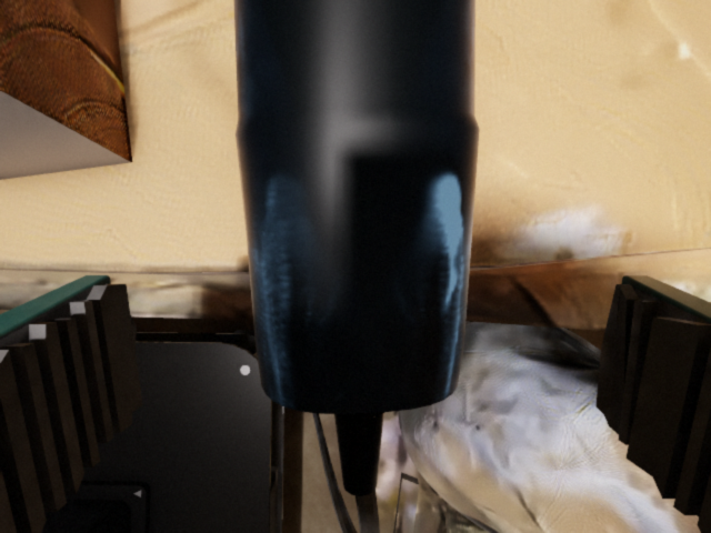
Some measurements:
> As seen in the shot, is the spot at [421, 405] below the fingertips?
yes
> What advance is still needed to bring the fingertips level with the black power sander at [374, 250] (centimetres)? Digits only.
2.3
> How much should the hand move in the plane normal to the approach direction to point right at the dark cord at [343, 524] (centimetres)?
0.8 to the left and 16.0 down
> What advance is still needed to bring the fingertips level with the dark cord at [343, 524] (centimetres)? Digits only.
12.0
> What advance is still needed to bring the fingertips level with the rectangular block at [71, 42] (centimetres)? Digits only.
7.6
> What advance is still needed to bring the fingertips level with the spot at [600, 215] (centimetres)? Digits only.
9.2
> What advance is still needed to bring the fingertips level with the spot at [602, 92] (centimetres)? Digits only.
10.6
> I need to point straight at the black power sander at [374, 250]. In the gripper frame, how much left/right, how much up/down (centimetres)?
0.2 to the right and 1.1 up
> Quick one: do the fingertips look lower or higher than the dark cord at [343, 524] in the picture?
higher
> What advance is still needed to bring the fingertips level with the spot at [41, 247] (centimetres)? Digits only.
8.8
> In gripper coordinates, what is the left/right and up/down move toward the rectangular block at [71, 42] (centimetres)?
8.7 to the left and 6.2 up
